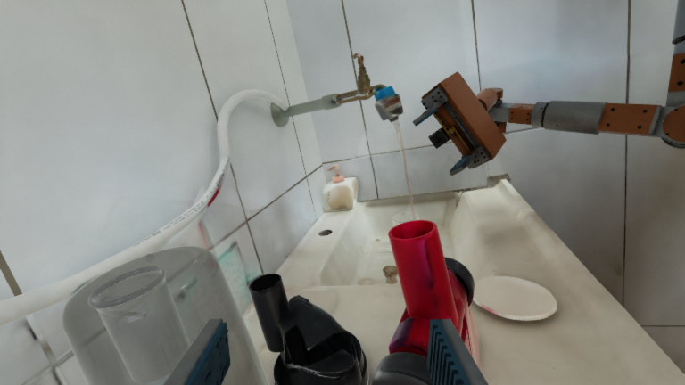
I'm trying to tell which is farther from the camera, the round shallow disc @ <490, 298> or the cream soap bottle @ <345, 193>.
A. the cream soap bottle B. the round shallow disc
A. the cream soap bottle

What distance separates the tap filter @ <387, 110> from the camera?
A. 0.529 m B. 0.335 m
A. 0.529 m

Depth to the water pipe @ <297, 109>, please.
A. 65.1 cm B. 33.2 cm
A. 65.1 cm

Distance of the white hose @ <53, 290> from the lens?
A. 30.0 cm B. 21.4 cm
B. 21.4 cm

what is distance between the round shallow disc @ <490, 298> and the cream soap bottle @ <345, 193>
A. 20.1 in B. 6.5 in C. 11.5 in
A. 20.1 in

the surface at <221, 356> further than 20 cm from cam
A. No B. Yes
A. No

